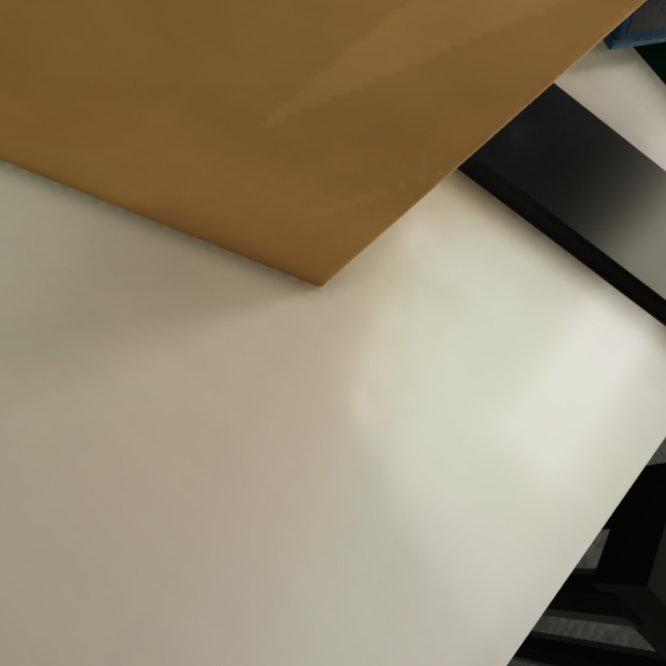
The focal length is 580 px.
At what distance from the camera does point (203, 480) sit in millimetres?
144

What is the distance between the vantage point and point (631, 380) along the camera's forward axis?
214 mm

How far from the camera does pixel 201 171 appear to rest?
136 mm

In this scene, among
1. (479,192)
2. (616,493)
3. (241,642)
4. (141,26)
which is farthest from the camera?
(479,192)

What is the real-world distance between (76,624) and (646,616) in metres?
0.246

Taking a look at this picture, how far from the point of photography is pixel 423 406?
177 millimetres

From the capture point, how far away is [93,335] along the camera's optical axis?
0.478 ft

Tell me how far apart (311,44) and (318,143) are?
0.023m

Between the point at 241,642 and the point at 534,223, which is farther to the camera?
the point at 534,223

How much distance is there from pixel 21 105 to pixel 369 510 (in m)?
0.131

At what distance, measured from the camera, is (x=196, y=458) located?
14.5 centimetres

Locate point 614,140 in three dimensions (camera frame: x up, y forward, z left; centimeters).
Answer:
(7.9, 24.3, -11.5)

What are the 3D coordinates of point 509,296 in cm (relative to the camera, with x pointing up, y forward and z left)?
(1.3, 20.5, -6.1)

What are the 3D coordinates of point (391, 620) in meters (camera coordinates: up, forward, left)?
(-0.074, 0.151, -0.015)

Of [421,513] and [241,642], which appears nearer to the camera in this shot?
[241,642]

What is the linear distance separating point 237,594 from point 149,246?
94 millimetres

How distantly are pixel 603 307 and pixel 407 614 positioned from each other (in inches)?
5.32

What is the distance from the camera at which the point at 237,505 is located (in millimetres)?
145

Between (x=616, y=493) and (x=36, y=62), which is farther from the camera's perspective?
(x=616, y=493)

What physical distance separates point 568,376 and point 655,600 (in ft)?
0.398

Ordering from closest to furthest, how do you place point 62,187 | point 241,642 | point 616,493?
point 241,642 → point 62,187 → point 616,493

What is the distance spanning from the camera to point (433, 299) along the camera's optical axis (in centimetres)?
19.2

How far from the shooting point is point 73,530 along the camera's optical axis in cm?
12.9
